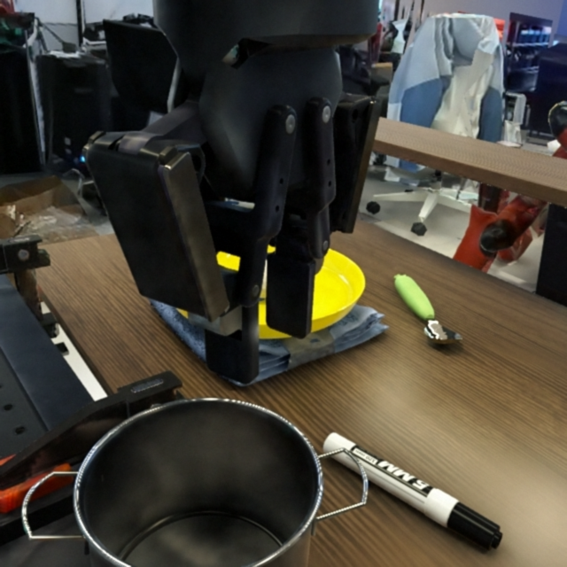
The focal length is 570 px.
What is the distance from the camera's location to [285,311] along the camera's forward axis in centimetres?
25.7

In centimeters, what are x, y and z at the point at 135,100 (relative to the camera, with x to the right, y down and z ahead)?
(-52.3, -64.5, 200.1)

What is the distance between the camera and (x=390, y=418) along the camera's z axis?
0.417 meters

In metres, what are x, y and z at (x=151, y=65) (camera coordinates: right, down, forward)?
(-0.455, -0.754, 1.961)

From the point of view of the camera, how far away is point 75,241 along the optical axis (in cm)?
70.9

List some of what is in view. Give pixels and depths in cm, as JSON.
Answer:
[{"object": "metal pot", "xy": [210, 496], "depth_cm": 28.9}, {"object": "green handled spoon", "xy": [410, 298], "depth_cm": 56.9}]

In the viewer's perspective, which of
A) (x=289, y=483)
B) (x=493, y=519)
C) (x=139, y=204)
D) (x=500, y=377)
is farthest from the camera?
(x=500, y=377)

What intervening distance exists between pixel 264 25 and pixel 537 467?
340mm

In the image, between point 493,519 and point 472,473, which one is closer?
point 493,519

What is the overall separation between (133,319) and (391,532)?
31.3cm

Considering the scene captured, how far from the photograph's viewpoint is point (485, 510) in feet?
1.121

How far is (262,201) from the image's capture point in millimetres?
188

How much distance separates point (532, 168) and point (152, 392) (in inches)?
18.66

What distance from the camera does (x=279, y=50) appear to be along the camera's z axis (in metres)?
0.180

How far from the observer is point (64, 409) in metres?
0.362

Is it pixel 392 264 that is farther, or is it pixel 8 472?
pixel 392 264

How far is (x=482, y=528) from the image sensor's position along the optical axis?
12.26 inches

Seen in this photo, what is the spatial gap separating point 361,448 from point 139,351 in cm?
21.7
